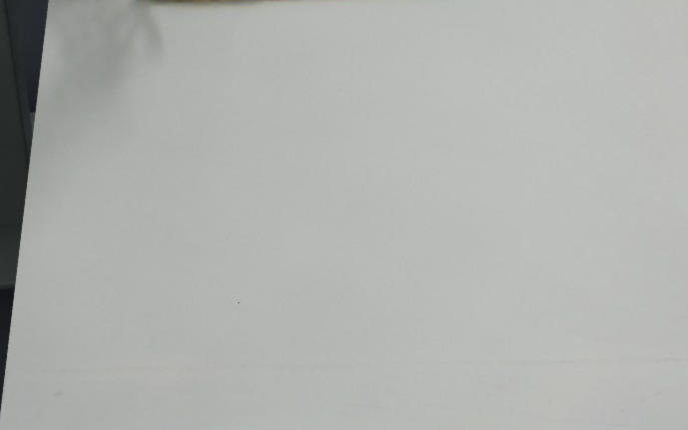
Question: Report the depth value at the point at [619, 348]. Reply in plain English.
Answer: The camera is 3.41 m from the point at [619, 348].

Question: Estimate depth: the point at [161, 0]. Reply in plain English.
Answer: 3.91 m.

Question: Estimate the distance between the camera and the point at [653, 39]. Reply in plain English.
Answer: Its depth is about 3.82 m.

Question: Need depth of the point at [340, 108] from the camera. Reply in plain English.
Answer: Roughly 3.74 m.

Question: Checking: how far is the point at [449, 175] from my camera right now? Reply in plain English.
Answer: 3.64 m, roughly.

Question: Report the depth value at the point at [209, 282]. Reply in plain English.
Answer: I'd say 3.51 m.

Question: Where along the depth axis is the point at [297, 353], counting from the camera? Reply in plain English.
Answer: Roughly 3.42 m.

